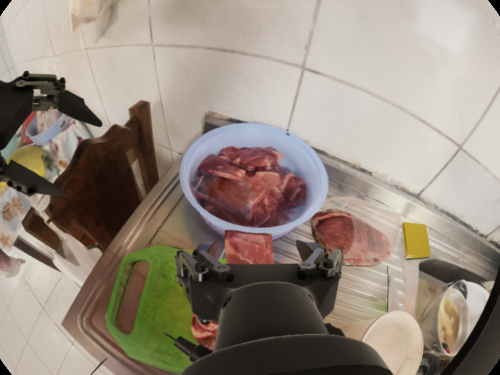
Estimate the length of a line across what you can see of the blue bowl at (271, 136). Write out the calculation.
Actual span ≈ 23.9 cm
Edges: (179, 169), (328, 187)
Span in pixels = √((328 − 179)² + (187 − 169)²) = 150 px
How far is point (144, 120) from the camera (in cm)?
41.3
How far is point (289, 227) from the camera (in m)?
0.263
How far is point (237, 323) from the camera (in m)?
0.063
